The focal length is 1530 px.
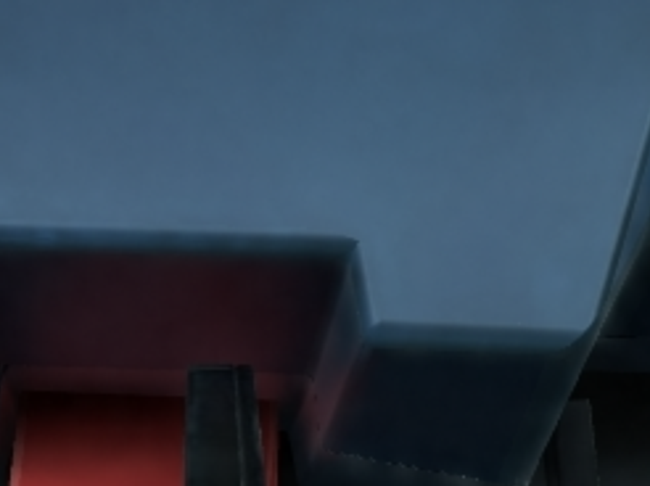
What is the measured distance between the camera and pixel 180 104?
0.527 ft

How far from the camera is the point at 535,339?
0.518 feet

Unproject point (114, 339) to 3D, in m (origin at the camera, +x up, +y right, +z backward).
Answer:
(-0.012, -0.025, -0.184)

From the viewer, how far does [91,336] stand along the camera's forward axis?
0.183 metres

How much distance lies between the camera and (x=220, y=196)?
6.24 inches

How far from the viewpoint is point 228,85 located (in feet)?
0.530

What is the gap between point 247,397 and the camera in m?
0.154

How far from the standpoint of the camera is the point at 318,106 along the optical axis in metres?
0.162

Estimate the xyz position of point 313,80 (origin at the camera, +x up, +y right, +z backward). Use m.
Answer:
(0.017, -0.001, -0.162)

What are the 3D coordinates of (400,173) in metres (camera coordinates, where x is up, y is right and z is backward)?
(0.007, 0.008, -0.161)

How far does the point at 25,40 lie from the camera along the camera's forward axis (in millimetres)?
161

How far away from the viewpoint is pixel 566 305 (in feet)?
0.520
